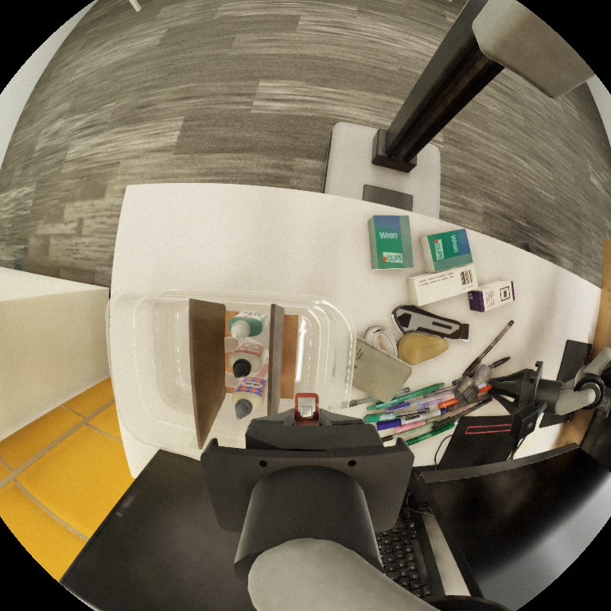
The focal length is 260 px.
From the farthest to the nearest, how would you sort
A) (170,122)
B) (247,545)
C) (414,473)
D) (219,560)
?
(170,122) > (414,473) > (219,560) > (247,545)

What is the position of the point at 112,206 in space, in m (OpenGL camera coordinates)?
(-1.048, 0.538, -1.040)

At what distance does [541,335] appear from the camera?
37.4 cm

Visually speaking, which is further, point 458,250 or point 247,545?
point 458,250

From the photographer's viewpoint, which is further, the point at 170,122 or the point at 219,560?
the point at 170,122

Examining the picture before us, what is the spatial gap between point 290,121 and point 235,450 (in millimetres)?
1318

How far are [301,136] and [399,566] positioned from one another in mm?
1460

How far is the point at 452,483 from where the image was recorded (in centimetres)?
25.0

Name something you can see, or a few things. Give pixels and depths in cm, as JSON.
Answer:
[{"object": "brown rectangular panel", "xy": [286, 323], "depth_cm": 35.5}]

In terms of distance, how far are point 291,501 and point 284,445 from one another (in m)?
0.04

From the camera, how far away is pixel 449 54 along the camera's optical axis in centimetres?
27.4

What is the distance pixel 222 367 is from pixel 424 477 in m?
0.32

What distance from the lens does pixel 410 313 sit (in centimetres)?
34.5

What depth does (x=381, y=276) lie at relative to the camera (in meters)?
0.36

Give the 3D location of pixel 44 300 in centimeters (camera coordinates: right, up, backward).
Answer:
(-104.1, 2.1, -63.8)

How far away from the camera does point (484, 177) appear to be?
1.04 meters

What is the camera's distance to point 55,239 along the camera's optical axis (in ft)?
3.44

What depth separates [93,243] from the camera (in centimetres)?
106.0
